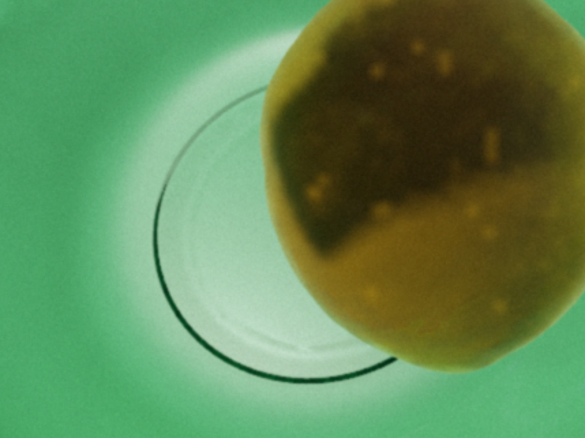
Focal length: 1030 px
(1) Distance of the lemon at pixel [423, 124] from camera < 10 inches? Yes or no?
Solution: Yes
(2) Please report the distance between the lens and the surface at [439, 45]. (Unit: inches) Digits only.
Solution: 5.4
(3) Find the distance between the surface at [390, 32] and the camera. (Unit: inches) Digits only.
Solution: 5.6
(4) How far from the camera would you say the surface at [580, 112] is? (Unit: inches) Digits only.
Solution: 5.5
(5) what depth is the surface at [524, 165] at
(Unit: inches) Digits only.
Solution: 5.3
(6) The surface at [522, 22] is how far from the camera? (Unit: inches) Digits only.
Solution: 5.6
